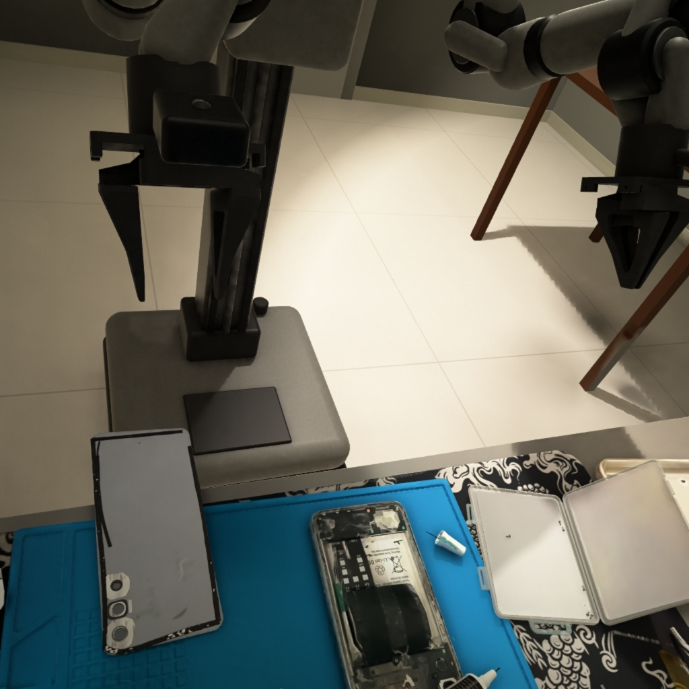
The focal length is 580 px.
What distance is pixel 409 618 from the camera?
39.0 centimetres

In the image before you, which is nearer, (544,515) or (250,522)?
(250,522)

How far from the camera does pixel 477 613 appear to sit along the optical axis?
1.378 feet

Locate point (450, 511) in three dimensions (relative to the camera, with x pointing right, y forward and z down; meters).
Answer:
(0.087, 0.476, 0.137)

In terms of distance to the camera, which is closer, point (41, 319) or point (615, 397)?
point (41, 319)

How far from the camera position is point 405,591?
0.405 m

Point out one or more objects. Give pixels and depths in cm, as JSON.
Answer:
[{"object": "grey phone back cover", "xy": [138, 498], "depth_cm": 41.4}, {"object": "disassembled phone", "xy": [381, 604], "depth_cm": 39.2}, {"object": "white box", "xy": [546, 564], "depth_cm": 46.0}]

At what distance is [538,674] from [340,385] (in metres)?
1.230

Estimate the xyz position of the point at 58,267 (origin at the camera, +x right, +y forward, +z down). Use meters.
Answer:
(-0.825, 1.674, -0.222)

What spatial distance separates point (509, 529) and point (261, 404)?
825mm

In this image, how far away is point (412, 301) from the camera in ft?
6.467

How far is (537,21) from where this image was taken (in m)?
0.642

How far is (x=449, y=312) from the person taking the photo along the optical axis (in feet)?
6.494

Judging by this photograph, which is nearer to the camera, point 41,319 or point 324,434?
point 324,434

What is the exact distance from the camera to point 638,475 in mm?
473

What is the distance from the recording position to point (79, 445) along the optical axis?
1.297 metres

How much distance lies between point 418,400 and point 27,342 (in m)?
1.040

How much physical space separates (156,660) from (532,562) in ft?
0.928
